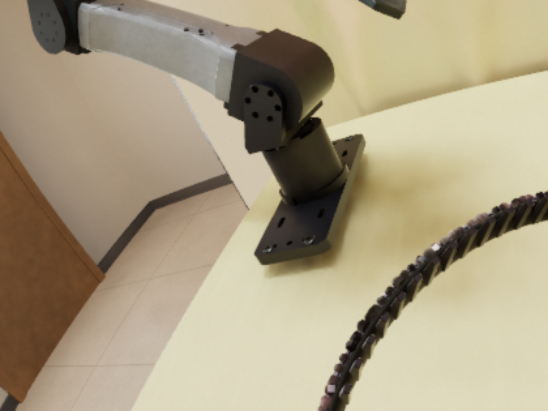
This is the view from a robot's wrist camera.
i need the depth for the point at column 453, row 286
0.262 m
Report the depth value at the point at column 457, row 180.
0.362 m
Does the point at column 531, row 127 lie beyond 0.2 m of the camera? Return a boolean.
True
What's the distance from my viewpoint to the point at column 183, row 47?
0.368 m
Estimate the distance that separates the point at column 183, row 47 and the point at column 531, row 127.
0.341 m
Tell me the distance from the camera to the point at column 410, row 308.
0.265 m
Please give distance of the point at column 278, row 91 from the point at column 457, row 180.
0.173 m
